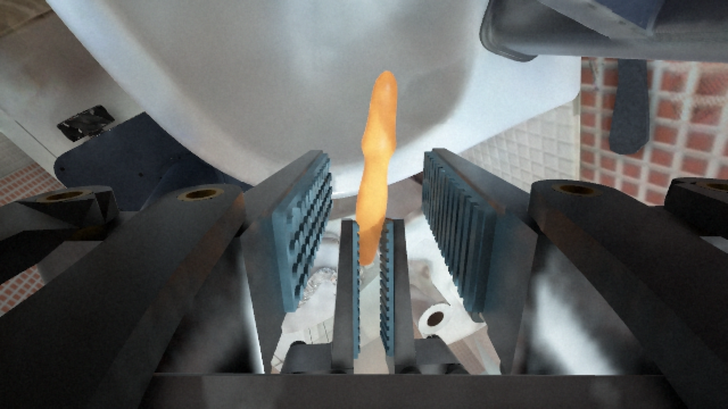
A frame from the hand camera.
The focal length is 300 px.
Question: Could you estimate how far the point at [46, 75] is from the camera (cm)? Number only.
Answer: 97.2

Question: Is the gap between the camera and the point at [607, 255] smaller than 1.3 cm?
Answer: no

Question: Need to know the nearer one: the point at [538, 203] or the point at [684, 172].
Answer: point at [538, 203]

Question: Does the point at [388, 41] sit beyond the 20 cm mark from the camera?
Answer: yes

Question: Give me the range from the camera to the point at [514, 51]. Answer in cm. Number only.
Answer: 23.7

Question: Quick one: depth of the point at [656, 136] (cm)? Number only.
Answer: 24.5

